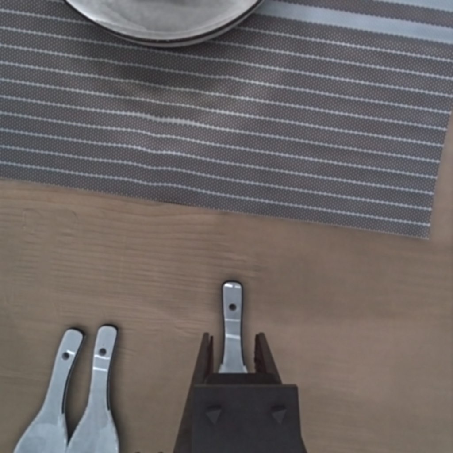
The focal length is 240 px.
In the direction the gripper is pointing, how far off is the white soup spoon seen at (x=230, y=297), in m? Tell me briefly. 0.032 metres more.
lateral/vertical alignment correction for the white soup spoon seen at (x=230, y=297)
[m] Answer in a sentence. 0.002 metres to the left and 0.024 metres up should do it.
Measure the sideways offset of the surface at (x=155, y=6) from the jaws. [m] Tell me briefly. Something like 0.058 metres to the left.
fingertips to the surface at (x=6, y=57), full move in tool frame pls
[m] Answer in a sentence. In the end effector's own frame, reaching the surface at (x=6, y=57) takes a move of 0.175 metres to the left, 0.209 metres up and 0.053 metres forward.
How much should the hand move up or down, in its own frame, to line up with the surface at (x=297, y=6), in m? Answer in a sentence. The up/down move of the end effector in its own frame that lines it up with the surface at (x=297, y=6) is 0.246 metres up.
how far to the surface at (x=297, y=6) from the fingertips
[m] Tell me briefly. 0.257 metres from the fingertips.
